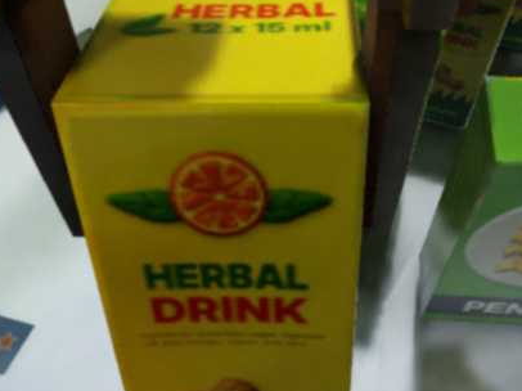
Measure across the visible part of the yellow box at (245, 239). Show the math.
Physical size ≈ 4.7 cm
Edge pixels: (86, 239), (360, 239)
Size in pixels = 360 − 86 = 274 px
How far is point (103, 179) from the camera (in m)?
0.102
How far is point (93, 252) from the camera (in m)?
0.111
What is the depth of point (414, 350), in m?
0.344
